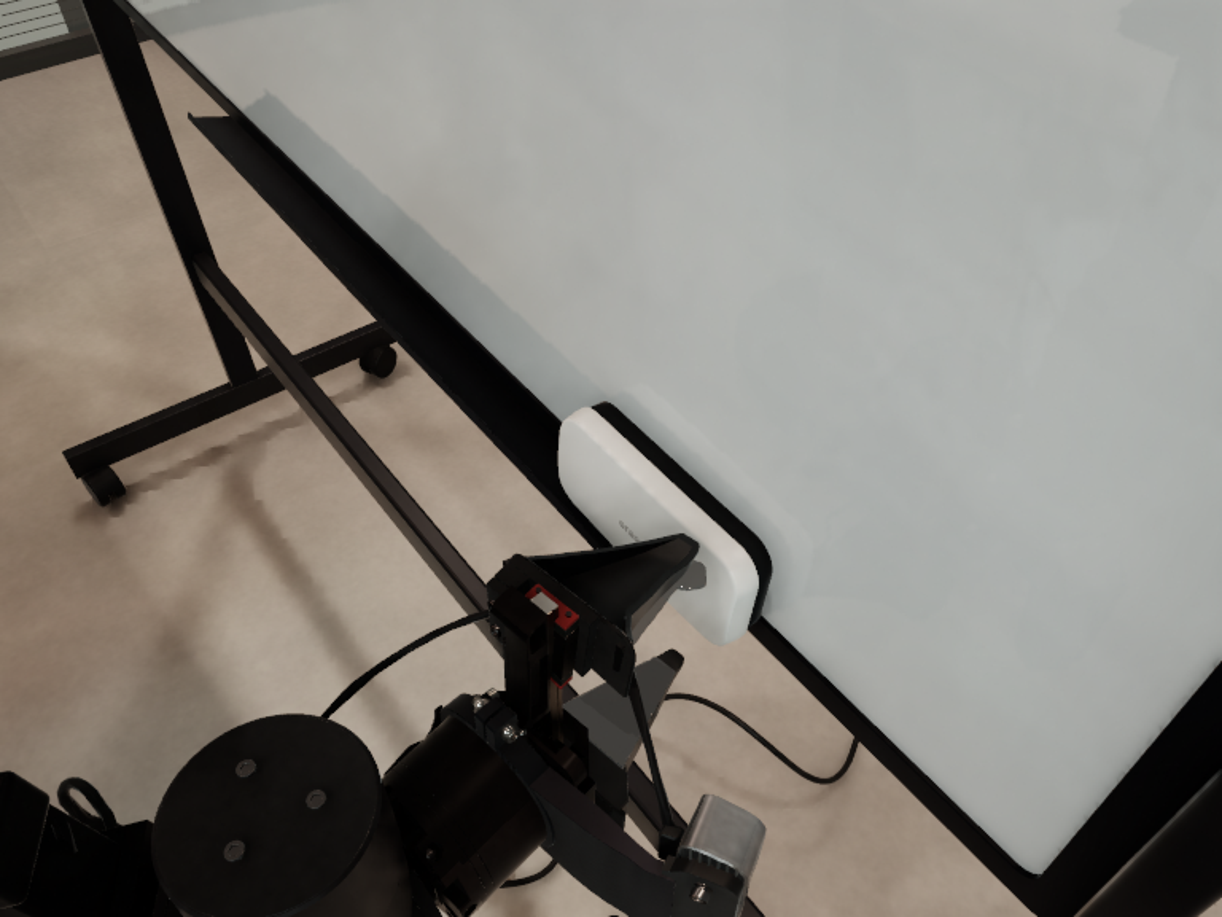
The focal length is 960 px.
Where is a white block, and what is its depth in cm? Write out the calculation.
Position in the image: (607, 483)
Edge pixels: (564, 420), (760, 616)
Size in the image = sqrt((760 - 564)^2 + (616 - 420)^2) = 277 px
Actual size ≈ 13.2 cm
Depth = focal length * actual size / size in the image = 960 * 13.2 / 277 = 45.7 cm
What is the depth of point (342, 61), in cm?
55.9
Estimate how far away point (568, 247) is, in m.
0.438
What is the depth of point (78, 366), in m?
1.622
